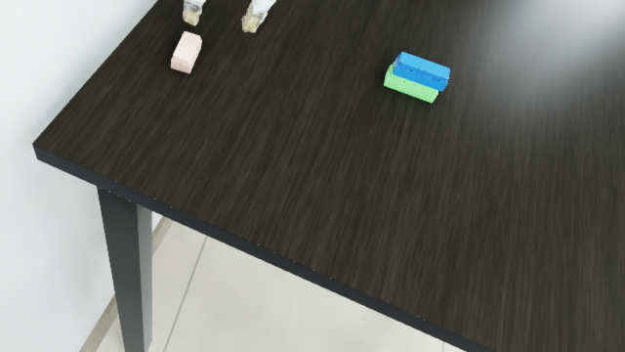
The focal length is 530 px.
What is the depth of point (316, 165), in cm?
49.6
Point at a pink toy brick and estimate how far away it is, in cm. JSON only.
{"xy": [185, 59], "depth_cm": 50.2}
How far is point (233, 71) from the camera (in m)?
0.53
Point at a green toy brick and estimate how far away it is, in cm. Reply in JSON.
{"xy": [400, 82], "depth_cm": 56.3}
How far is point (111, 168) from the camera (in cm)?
44.3
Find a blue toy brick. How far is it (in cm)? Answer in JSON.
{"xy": [437, 72], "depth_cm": 54.7}
